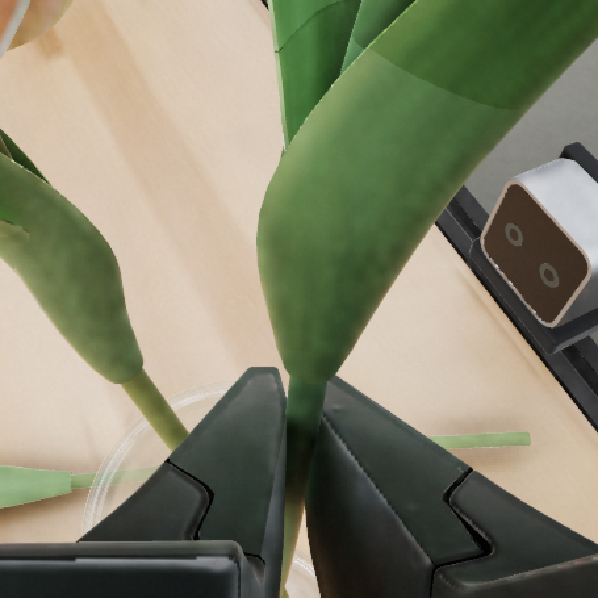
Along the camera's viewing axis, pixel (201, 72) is 35 centimeters out.
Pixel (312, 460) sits 10 centimeters from the camera.
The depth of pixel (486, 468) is 27 centimeters.
